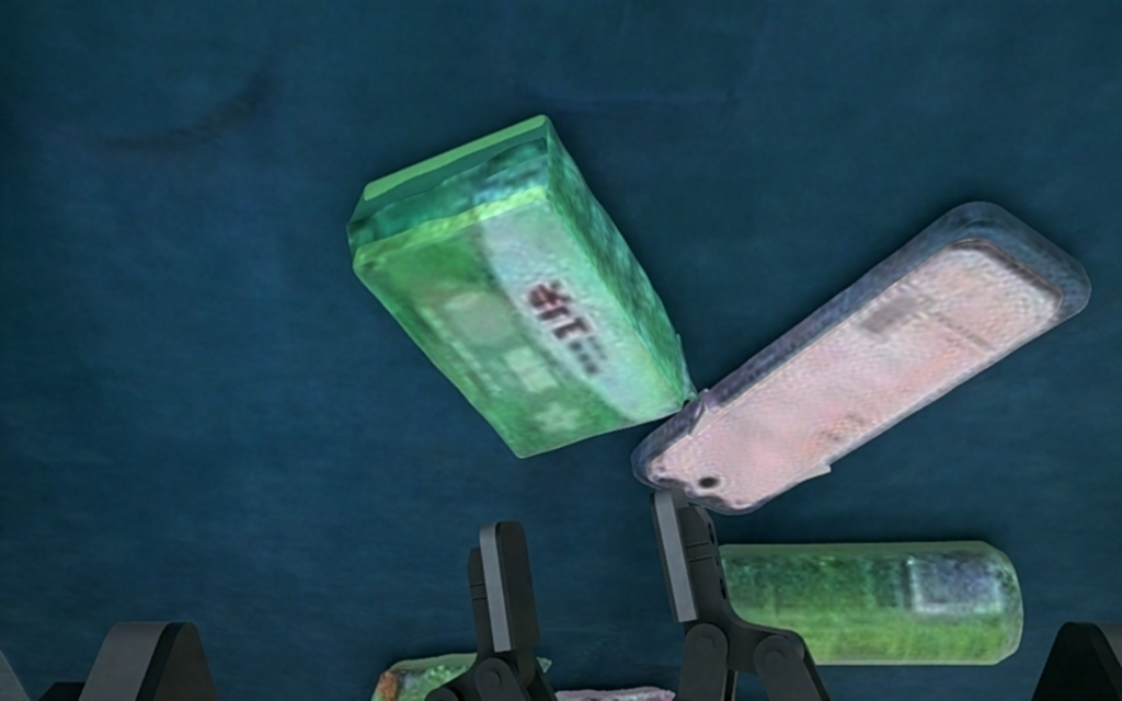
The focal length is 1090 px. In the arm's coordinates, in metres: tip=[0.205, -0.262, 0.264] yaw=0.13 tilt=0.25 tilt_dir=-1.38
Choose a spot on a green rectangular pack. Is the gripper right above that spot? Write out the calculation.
Green rectangular pack: at (442, 263)
Where the gripper would land: above the picture
Gap right in the picture ~ -0.039 m
Gap up in the picture ~ -0.123 m
Picture right, in the arm's axes = (cos(yaw), sin(yaw)) = (cos(0.13), sin(0.13)) = (0.992, 0.130)
Picture up, in the arm's axes = (-sin(yaw), cos(yaw)) = (-0.130, 0.992)
Move = gap right * picture right + gap up * picture up = -0.039 * (0.992, 0.130) + (-0.123) * (-0.130, 0.992) = (-0.023, -0.127) m
Target = tip + move = (0.205, -0.262) + (-0.023, -0.127) = (0.182, -0.389) m
Distance to move = sqrt((-0.023)**2 + (-0.127)**2) = 0.129 m
Lined up (within 0.02 m)? 0.129 >= 0.02, so no
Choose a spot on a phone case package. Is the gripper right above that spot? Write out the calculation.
Phone case package: at (746, 425)
Where the gripper would land: above the picture
Gap right in the picture ~ 0.070 m
Gap up in the picture ~ -0.237 m
Picture right, in the arm's axes = (cos(yaw), sin(yaw)) = (cos(0.13), sin(0.13)) = (0.992, 0.130)
Picture up, in the arm's axes = (-sin(yaw), cos(yaw)) = (-0.130, 0.992)
Move = gap right * picture right + gap up * picture up = 0.070 * (0.992, 0.130) + (-0.237) * (-0.130, 0.992) = (0.100, -0.226) m
Target = tip + move = (0.205, -0.262) + (0.100, -0.226) = (0.305, -0.488) m
Distance to move = sqrt(0.100**2 + (-0.226)**2) = 0.247 m
Lined up (within 0.02 m)? 0.247 >= 0.02, so no
